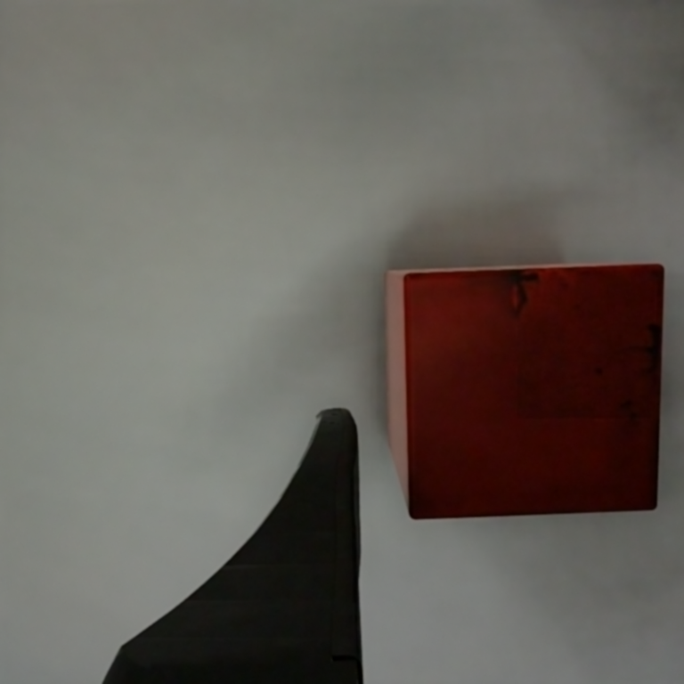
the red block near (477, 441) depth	11.6 cm
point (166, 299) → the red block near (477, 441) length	9.2 cm
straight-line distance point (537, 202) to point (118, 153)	11.1 cm
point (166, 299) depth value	16.1 cm
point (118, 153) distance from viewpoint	15.6 cm
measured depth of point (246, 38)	15.3 cm
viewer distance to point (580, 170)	15.8 cm
